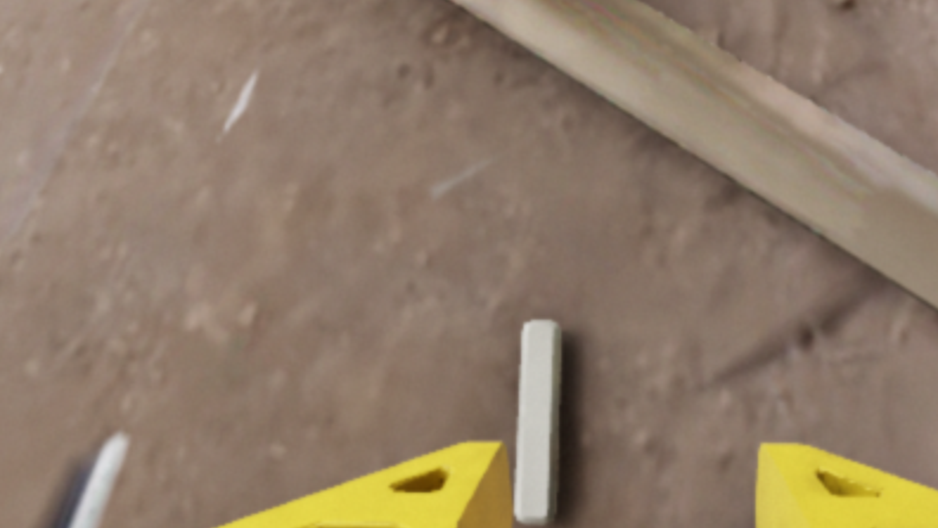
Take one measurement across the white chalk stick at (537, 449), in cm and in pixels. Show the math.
Real size: about 3.5 cm
Edge pixels: (534, 523), (543, 319)
Size in pixels = sqrt((543 - 534)^2 + (523 - 319)^2) = 204 px
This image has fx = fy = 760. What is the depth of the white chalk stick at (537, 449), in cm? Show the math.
Depth = focal length * real size / size in pixels = 760 * 3.5 / 204 = 13.0 cm
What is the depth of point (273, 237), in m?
0.158
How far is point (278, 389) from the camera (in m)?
0.147
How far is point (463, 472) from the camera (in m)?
0.081
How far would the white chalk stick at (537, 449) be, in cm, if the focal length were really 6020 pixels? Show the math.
Depth = focal length * real size / size in pixels = 6020 * 3.5 / 204 = 103.3 cm
